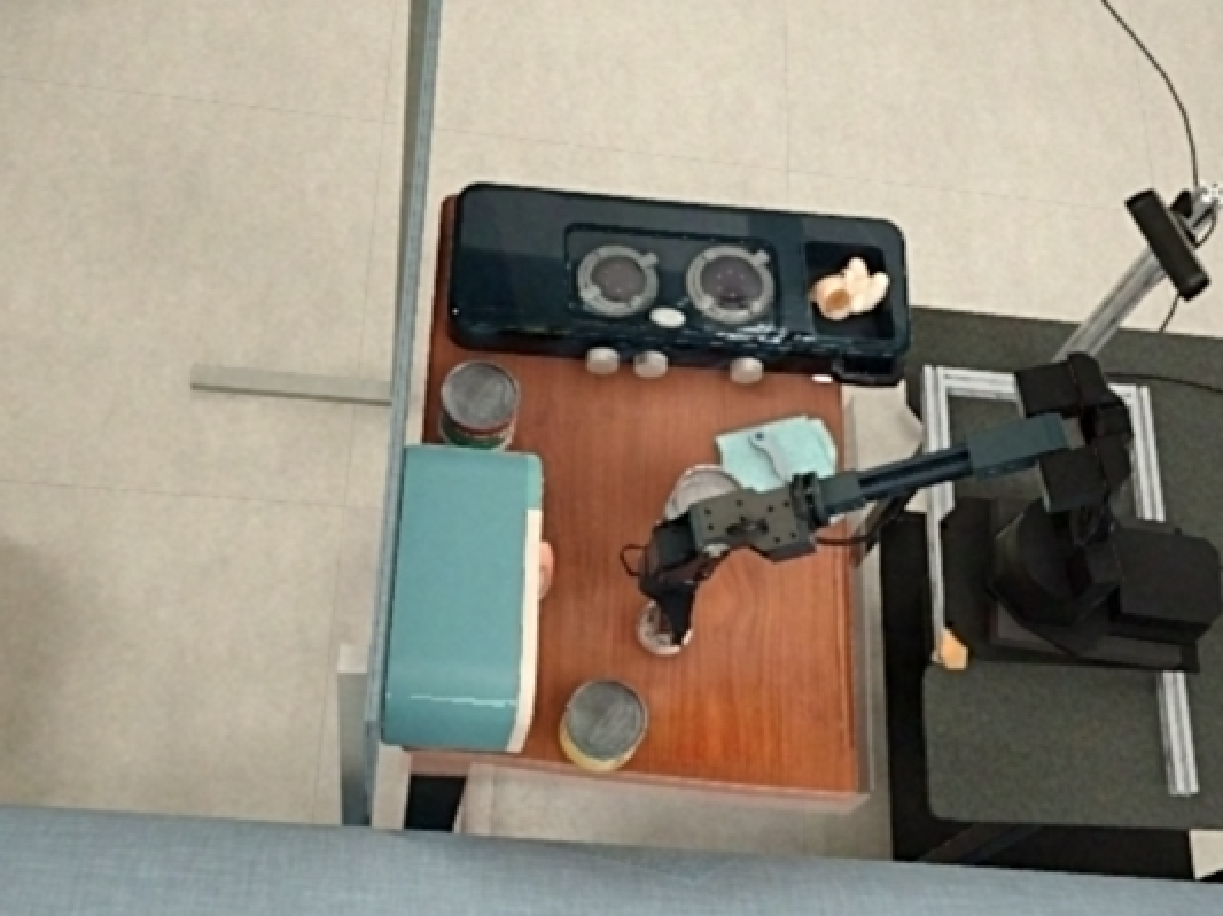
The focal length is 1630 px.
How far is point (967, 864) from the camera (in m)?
1.682
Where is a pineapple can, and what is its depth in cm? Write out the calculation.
Position in the image: (590, 738)
Edge pixels: (589, 766), (618, 679)
Apparent size = sqrt((618 - 589)^2 + (766 - 679)^2) = 92 px
Real size ≈ 7.3 cm
Distance = focal length * real size / apparent size = 1630 * 7.3 / 92 = 129.3 cm
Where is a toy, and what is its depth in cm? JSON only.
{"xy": [845, 299], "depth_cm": 150.7}
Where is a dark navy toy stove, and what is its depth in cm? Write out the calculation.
Position in the image: (687, 299)
Edge pixels: (449, 268), (910, 311)
Apparent size = sqrt((910 - 449)^2 + (311 - 268)^2) = 463 px
Real size ≈ 42.7 cm
Distance = focal length * real size / apparent size = 1630 * 42.7 / 463 = 150.3 cm
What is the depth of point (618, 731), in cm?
129.8
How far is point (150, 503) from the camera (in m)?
2.044
